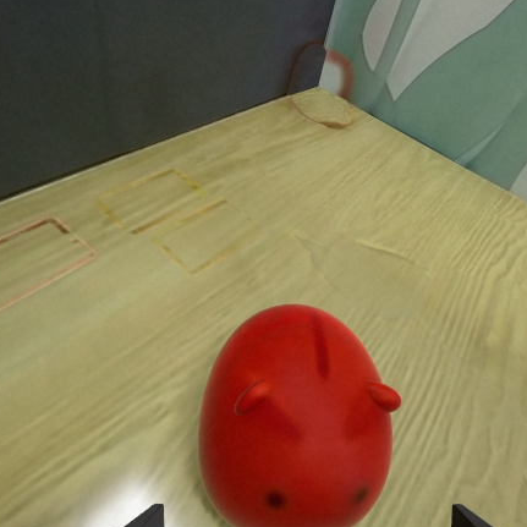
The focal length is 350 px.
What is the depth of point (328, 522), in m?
0.151
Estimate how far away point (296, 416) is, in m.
0.152
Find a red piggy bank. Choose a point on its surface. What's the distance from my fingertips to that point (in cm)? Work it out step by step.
Where the fingertips would meet: at (307, 521), depth: about 11.1 cm
Red piggy bank: at (283, 411), depth: about 15.3 cm
Ahead = object depth - fingertip depth = 15.3 - 11.1 = 4.2 cm
Right of the fingertips: about -1.0 cm
Down from the fingertips: about -1.4 cm
Straight-line distance = sqrt(ahead^2 + right^2 + down^2) = sqrt(4.2^2 + (-1.0)^2 + (-1.4)^2) = 4.5 cm
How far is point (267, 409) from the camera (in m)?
0.154
